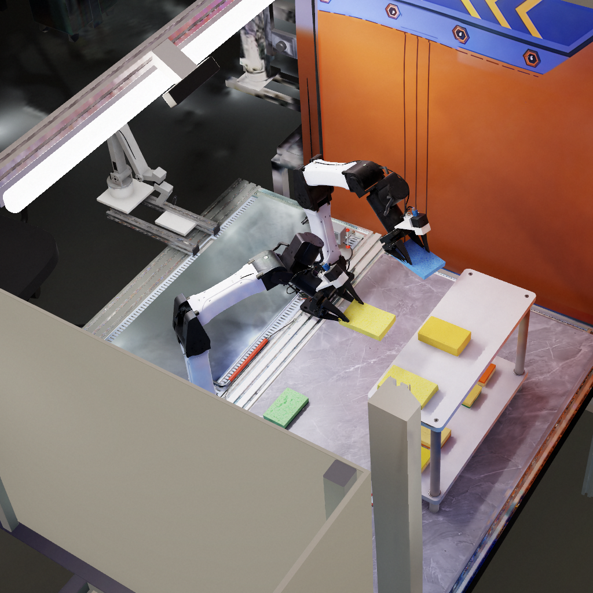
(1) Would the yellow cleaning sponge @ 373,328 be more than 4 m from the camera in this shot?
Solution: no
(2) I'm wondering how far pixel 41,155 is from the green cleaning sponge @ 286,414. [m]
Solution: about 1.01 m
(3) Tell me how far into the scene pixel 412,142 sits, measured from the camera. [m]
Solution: about 3.27 m
